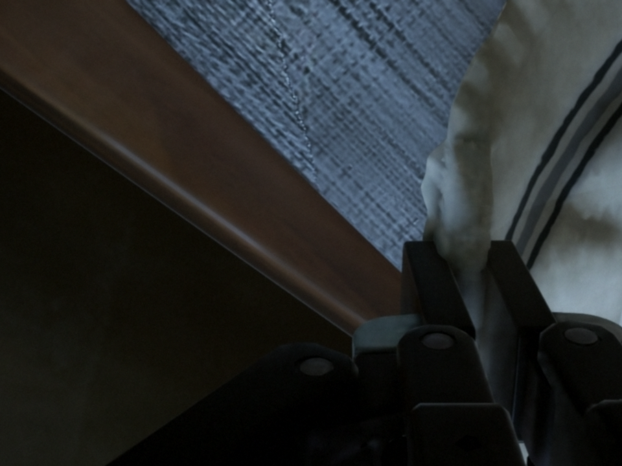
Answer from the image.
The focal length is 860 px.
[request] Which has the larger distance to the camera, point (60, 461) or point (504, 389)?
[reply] point (60, 461)
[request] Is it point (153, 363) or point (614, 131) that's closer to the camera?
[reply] point (614, 131)
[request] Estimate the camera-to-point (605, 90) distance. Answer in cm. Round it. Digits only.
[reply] 19
